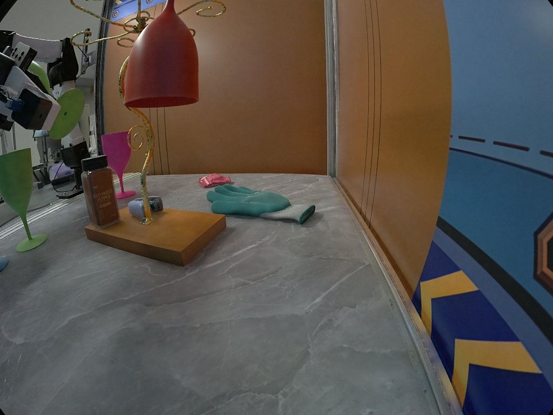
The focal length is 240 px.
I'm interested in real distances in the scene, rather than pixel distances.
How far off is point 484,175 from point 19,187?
1.863 ft

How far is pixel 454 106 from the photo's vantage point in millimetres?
149

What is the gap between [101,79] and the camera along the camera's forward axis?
2.421 feet

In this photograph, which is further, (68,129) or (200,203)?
(200,203)

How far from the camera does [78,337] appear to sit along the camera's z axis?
0.127 m

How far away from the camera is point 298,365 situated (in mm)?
137

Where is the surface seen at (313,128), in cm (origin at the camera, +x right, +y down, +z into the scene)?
(12.6, -27.0, 76.7)

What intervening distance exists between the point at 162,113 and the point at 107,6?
708mm

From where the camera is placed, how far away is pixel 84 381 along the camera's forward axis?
9.2cm

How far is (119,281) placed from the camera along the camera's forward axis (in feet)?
0.691

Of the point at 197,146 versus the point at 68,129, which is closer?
the point at 68,129

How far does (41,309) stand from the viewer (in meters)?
0.140

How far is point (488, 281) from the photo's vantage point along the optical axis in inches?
4.30

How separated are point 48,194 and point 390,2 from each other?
111.1 centimetres

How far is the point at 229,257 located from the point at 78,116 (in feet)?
0.992

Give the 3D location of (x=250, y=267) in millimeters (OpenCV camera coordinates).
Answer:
(-28, 66, 254)

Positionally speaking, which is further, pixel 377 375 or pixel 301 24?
pixel 301 24
